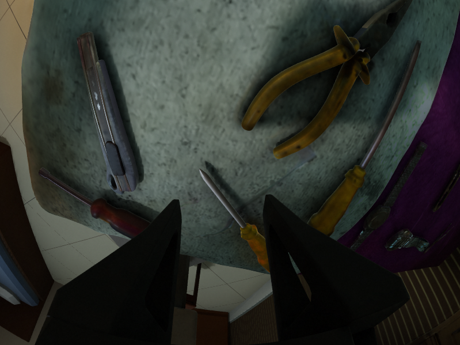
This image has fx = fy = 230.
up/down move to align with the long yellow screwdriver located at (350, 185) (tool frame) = down: 0.9 inches
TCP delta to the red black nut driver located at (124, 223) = left: 3.1 inches, then down: 2.5 inches, then forward: 1.6 inches
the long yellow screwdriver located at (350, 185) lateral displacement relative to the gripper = right: 4.2 inches
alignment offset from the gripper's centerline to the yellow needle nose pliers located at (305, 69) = right: 1.9 inches, then up: 2.4 inches
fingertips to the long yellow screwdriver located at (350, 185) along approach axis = 1.7 inches
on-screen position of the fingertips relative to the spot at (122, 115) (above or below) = below
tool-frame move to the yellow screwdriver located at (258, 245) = right: 1.5 inches, then down: 3.6 inches, then forward: 1.6 inches
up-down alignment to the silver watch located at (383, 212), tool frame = down: 3.0 inches
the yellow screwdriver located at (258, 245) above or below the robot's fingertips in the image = below
